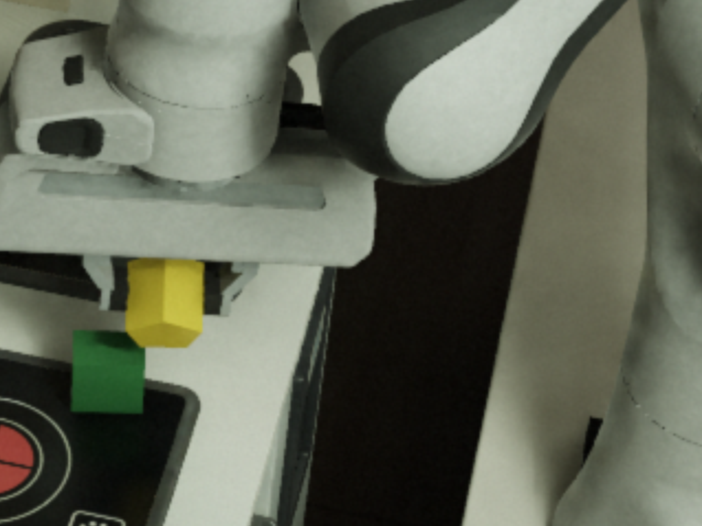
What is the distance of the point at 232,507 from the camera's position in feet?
4.476

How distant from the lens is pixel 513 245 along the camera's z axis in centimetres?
236.7

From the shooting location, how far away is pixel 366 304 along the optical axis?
2.291 meters

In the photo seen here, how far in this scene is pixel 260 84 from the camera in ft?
4.013

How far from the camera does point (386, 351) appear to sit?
2.251m

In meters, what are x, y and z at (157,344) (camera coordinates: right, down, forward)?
(-0.101, 0.043, 1.360)

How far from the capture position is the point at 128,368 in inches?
54.24

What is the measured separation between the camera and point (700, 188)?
1329 mm

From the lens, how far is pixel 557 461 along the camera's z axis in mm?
1570
